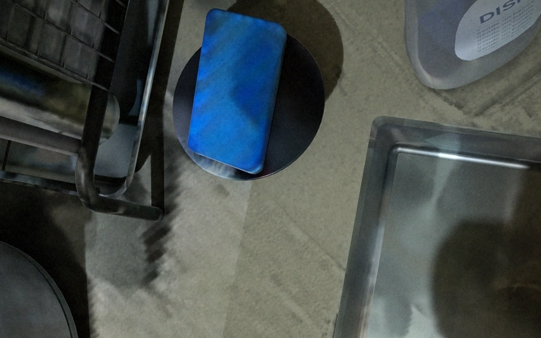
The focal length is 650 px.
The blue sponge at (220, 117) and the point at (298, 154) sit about 71 millimetres from each other.
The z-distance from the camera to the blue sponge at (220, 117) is 535 millimetres.
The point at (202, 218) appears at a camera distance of 623 millimetres.
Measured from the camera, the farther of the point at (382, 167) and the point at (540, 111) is the point at (382, 167).
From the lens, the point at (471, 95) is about 568 millimetres away.
